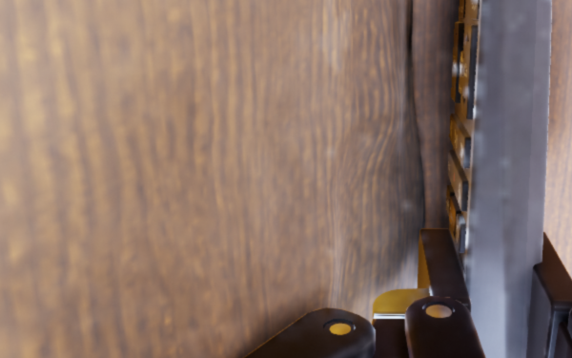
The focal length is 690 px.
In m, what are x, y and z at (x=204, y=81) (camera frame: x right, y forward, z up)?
(-0.011, 0.097, 0.013)

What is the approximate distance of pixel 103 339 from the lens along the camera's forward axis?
0.299 feet

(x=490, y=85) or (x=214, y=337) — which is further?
(x=490, y=85)

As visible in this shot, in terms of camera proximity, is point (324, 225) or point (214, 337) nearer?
point (214, 337)

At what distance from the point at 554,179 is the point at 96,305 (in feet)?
0.477

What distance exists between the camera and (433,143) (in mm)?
169

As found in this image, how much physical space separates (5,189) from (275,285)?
5.1cm

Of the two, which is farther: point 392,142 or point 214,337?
point 392,142

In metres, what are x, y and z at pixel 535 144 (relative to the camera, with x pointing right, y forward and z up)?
(0.050, 0.135, 0.007)

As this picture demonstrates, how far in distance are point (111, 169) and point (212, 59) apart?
0.070 ft

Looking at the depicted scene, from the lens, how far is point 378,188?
14.8 cm

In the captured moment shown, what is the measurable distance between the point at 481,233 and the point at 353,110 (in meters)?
0.036

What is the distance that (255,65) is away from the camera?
10.5 cm

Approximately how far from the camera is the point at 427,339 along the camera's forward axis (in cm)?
11.2

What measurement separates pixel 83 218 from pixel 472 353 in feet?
0.205

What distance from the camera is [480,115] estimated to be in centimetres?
13.0

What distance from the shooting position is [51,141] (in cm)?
8.2

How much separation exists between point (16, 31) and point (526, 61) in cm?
9.2

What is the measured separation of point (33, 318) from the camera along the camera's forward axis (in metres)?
0.084

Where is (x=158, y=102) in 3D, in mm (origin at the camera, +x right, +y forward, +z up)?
(-16, 92, 10)

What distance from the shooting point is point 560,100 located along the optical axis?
0.607ft
